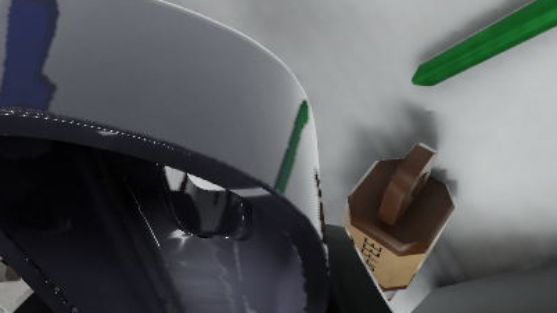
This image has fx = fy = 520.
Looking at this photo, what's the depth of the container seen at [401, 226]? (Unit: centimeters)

Around 21.8 cm

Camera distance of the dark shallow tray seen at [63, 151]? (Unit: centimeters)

Around 5.1 cm

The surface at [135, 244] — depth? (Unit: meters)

Around 0.072 m

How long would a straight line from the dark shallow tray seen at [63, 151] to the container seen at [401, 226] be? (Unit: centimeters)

Around 18.4 cm

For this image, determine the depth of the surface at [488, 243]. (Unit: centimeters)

Around 24.3 cm

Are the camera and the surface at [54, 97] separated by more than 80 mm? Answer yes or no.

No

